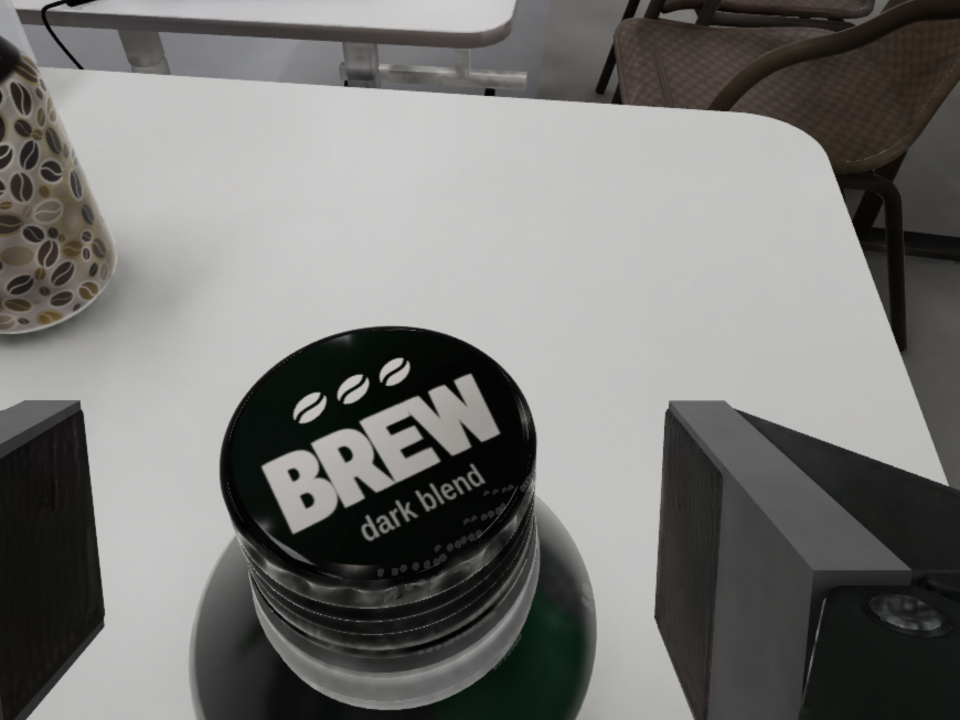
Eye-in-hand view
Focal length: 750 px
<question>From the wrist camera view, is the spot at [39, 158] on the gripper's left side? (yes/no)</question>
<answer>Yes</answer>
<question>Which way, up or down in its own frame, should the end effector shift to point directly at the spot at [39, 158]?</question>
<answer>up</answer>
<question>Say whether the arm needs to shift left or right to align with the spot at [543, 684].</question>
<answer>right</answer>
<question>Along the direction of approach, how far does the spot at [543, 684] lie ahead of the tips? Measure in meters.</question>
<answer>0.006</answer>
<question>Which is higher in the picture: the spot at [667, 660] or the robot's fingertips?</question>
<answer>The robot's fingertips</answer>
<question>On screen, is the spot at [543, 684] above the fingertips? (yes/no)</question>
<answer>No</answer>
